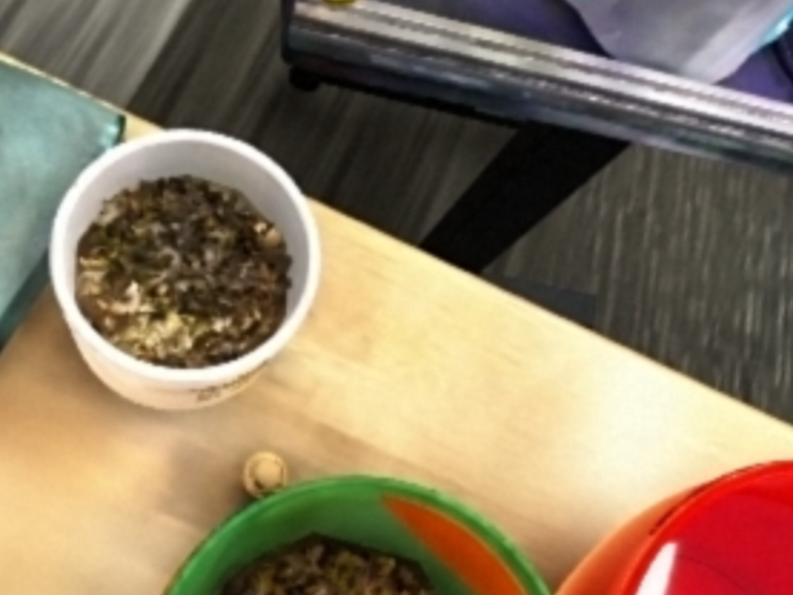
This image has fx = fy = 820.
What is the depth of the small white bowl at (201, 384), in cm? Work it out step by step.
Real span ≈ 8.5 cm
Edge pixels: (86, 358), (279, 165)
Span in the image = √((279 - 86)² + (358 - 165)²) = 273 px
Depth = focal length · real span / span in the image = 820 · 8.5 / 273 = 25.5 cm
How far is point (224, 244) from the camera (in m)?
0.262
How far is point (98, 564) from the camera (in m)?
0.275
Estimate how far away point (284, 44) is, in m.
0.573
